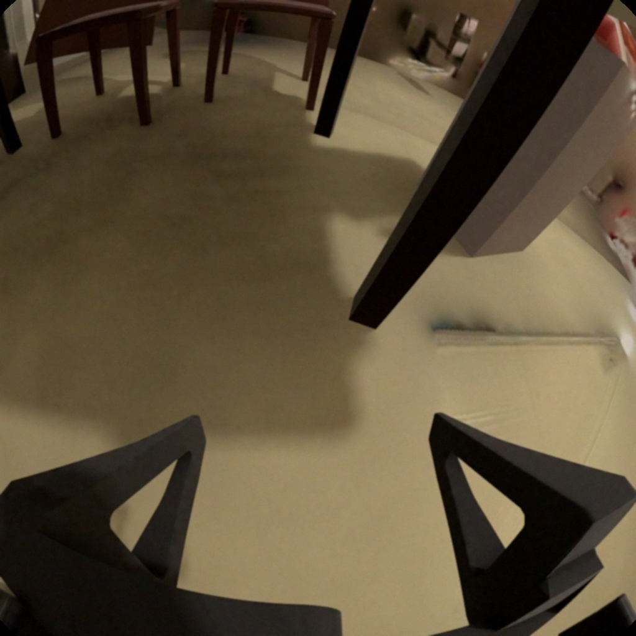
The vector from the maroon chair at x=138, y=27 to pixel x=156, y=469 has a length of 112 centimetres.
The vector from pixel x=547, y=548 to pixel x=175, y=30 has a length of 155 centimetres.
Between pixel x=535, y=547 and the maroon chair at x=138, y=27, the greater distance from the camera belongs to the maroon chair at x=138, y=27.
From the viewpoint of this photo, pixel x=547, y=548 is 4 centimetres away.
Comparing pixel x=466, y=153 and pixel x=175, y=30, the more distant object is pixel x=175, y=30.
